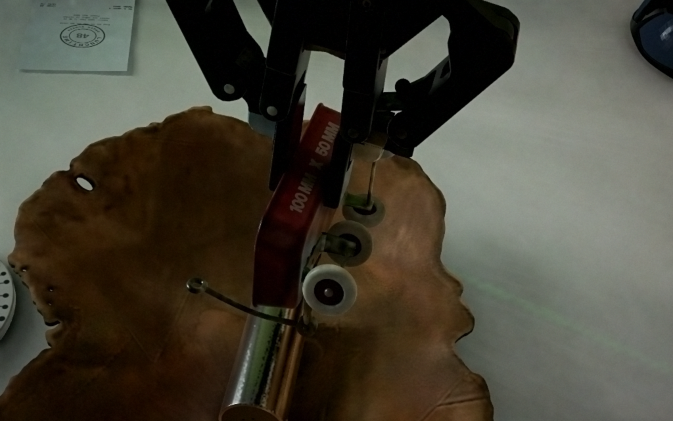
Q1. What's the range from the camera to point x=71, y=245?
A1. 44.2cm.

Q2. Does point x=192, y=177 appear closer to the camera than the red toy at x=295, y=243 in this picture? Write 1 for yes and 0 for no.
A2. 0

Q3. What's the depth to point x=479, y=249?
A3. 53.4cm.

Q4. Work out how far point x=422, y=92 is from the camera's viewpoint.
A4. 33.2cm.

